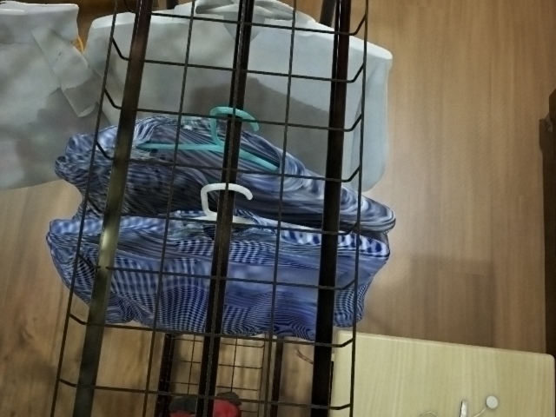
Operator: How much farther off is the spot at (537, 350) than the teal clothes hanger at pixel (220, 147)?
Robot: ~133 cm
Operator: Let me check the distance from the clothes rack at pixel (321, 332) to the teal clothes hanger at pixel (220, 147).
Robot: ~31 cm
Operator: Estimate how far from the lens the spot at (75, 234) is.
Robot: ~100 cm
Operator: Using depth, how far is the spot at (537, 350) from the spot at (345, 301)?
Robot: ~125 cm
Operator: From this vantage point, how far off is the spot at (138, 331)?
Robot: ~223 cm
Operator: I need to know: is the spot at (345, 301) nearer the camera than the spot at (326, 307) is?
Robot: no
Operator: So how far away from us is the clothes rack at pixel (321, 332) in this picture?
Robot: ~74 cm
